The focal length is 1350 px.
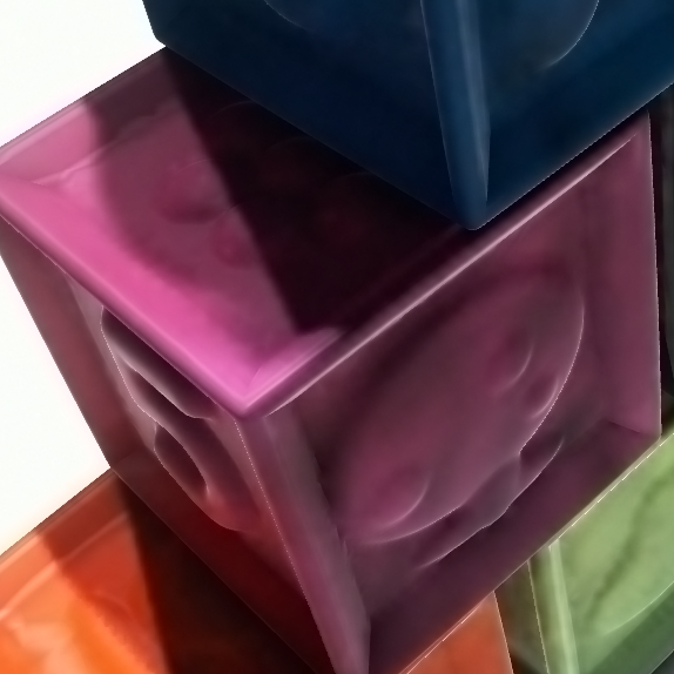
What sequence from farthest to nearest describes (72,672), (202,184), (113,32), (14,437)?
(113,32) > (14,437) > (72,672) > (202,184)

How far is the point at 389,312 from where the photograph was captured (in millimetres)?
122

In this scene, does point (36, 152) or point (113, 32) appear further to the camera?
point (113, 32)

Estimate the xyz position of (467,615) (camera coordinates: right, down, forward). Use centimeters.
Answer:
(1.6, 3.3, 16.1)

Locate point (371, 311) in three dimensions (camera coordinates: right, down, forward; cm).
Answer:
(0.3, -0.2, 12.1)

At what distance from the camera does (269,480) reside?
12.2 cm

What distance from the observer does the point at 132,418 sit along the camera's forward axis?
0.566ft

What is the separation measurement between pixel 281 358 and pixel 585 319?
45mm

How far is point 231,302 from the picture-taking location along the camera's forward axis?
131 mm

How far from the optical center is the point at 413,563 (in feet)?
0.500

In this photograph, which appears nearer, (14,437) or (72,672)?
(72,672)

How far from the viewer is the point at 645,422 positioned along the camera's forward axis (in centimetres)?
16.6

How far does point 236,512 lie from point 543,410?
0.036 m

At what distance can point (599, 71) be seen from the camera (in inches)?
5.09

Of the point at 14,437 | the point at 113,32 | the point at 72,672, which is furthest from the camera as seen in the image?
the point at 113,32

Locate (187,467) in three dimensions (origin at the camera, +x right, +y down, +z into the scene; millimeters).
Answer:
(-17, 15, 159)

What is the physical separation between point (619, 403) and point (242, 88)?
0.059 metres

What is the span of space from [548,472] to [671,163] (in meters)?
0.040

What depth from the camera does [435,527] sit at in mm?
152

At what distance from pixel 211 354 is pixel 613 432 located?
0.210ft

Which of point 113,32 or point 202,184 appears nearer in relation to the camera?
point 202,184

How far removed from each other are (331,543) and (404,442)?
1.3 cm

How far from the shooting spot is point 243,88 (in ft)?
0.475
